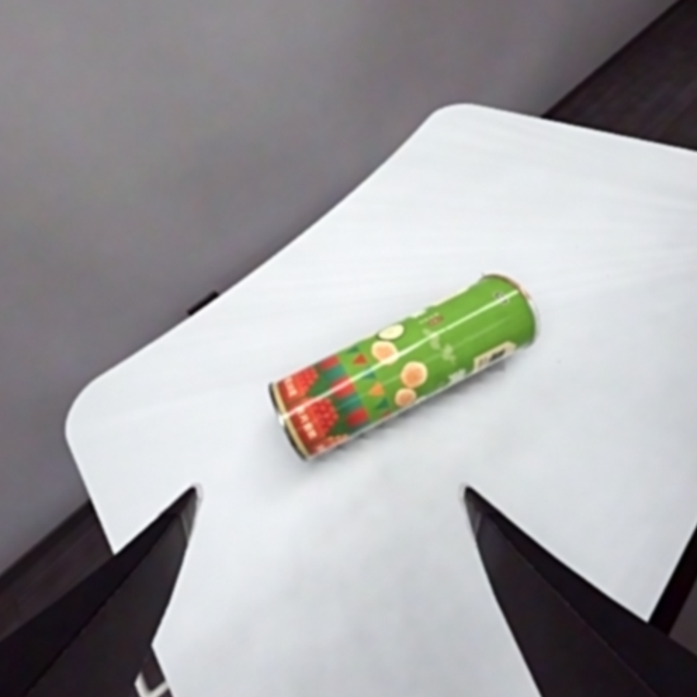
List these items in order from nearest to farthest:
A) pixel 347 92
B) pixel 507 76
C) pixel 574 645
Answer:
pixel 574 645 → pixel 347 92 → pixel 507 76

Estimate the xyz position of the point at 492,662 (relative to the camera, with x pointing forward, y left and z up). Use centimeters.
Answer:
(18.9, -8.4, -18.9)

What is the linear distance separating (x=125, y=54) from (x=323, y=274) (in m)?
0.427

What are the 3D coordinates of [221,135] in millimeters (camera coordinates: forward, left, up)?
(540, 242, 392)

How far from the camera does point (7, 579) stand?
76.7 centimetres

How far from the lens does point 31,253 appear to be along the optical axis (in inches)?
17.09

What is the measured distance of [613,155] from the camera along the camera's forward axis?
39.9 centimetres

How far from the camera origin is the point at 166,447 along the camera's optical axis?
10.62 inches

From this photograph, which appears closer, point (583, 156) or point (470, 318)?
point (470, 318)

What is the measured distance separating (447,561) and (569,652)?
17.2 cm

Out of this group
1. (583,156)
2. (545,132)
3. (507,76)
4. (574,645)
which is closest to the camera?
(574,645)

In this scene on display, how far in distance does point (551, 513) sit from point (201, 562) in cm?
26.0

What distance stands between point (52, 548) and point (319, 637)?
3.744ft

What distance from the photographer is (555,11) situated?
3.552 ft

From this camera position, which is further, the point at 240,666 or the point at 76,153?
the point at 76,153

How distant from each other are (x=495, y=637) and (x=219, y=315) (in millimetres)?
356

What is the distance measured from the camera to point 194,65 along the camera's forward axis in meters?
0.455

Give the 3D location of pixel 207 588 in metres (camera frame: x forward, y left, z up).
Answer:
(0.216, 0.108, -0.179)

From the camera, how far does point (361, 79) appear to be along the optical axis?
0.688m

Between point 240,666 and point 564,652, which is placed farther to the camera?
point 240,666

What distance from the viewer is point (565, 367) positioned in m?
0.274

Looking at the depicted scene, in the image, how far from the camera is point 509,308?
23.1cm

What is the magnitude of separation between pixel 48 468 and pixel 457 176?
1.051m
